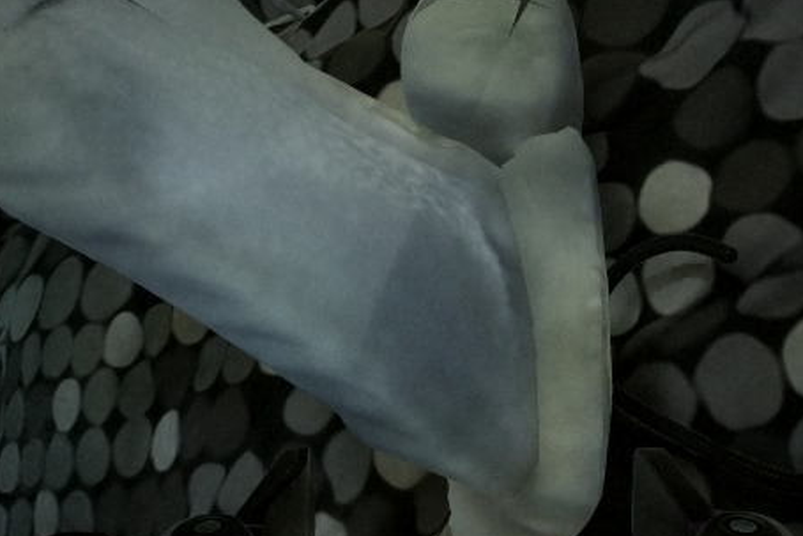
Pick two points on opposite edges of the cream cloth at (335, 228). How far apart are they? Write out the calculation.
Actual size ≈ 12.4 cm
Opposite edges: (31, 228), (603, 228)
Apparent size = 603 − 31 = 572 px
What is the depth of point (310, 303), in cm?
14.6
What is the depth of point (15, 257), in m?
0.536
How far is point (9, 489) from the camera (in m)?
0.443
